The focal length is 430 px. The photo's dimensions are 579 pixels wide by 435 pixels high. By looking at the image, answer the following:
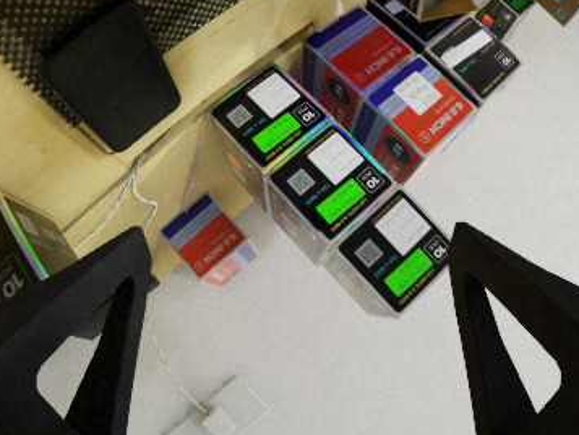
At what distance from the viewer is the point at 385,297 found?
15.29 inches

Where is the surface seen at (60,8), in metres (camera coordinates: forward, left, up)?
(0.200, 0.132, 0.120)

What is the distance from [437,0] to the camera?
1.085ft

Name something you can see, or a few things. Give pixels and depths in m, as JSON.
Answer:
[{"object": "black box", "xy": [304, 211], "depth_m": 0.406}, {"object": "red-blue box", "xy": [417, 133], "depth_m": 0.425}]

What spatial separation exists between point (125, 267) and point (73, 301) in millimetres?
26

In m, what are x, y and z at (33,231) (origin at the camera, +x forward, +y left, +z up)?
(0.290, 0.200, -0.011)

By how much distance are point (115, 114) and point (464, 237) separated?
281 mm

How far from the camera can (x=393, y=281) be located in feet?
1.284

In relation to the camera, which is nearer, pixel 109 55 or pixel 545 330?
pixel 545 330

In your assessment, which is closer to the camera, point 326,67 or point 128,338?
point 128,338

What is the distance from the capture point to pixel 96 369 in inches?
3.87

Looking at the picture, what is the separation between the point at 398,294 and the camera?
15.30 inches

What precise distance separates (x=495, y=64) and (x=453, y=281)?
435mm

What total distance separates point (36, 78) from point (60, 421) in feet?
0.764

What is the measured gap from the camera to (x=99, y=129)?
11.91 inches

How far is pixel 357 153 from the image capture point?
42.1cm

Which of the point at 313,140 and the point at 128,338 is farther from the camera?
the point at 313,140

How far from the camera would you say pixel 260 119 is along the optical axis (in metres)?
0.427
